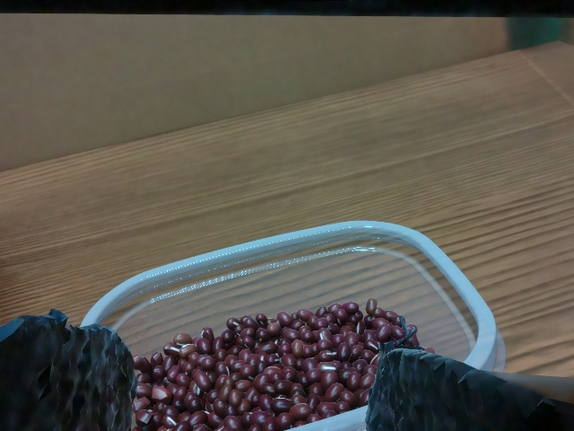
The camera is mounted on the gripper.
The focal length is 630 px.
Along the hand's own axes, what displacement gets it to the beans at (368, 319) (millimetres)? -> Right: 45 mm, down: 58 mm and forward: 190 mm
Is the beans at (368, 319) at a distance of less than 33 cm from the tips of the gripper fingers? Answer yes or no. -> Yes
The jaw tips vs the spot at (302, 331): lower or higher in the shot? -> Lower
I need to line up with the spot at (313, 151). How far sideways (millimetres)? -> Right: 29 mm
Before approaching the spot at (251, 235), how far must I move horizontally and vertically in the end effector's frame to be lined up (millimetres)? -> Left: 19 mm and down: 48 mm
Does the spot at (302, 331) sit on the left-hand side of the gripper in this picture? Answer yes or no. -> No
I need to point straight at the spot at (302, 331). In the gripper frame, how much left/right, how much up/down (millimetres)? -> Right: 13 mm and down: 60 mm
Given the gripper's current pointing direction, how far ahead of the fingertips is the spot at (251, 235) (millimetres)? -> Approximately 330 mm
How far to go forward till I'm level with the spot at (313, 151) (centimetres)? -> Approximately 44.1 cm
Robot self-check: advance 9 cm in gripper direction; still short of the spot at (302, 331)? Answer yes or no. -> Yes
